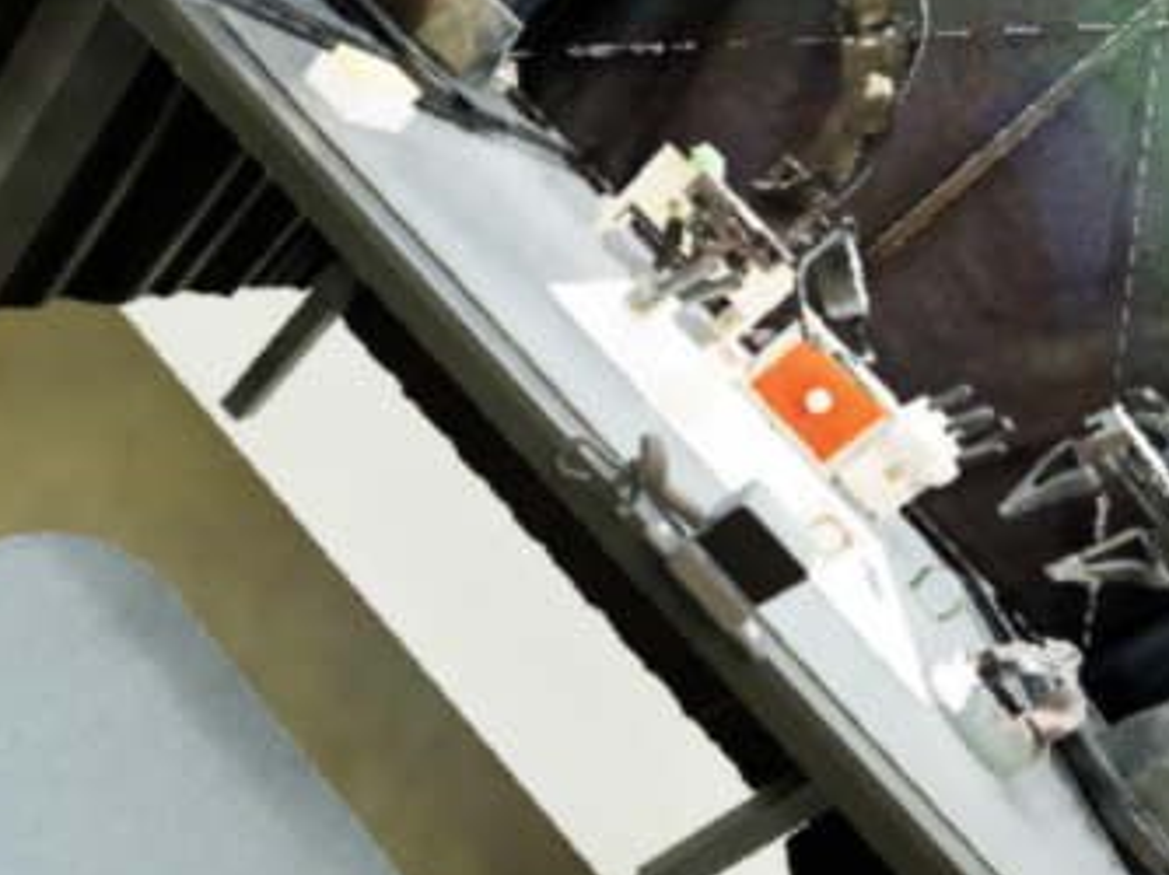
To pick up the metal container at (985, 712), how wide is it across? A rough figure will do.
8 cm.
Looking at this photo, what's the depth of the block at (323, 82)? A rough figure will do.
41 cm.
